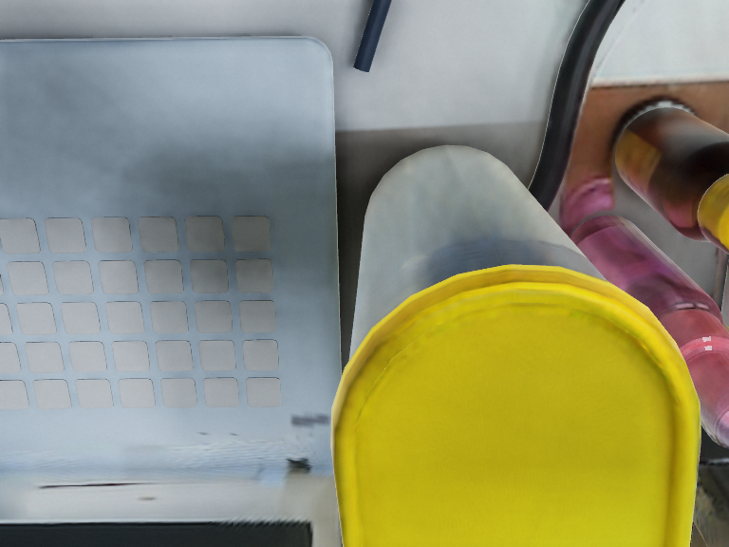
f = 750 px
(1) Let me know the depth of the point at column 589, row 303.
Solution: about 16.1 cm
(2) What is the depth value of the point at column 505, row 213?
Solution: about 21.5 cm
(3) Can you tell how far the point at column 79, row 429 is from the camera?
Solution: about 34.5 cm
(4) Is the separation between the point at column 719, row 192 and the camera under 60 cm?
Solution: yes
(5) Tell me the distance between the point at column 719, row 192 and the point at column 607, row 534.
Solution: about 11.2 cm
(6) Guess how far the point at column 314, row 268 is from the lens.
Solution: about 31.3 cm
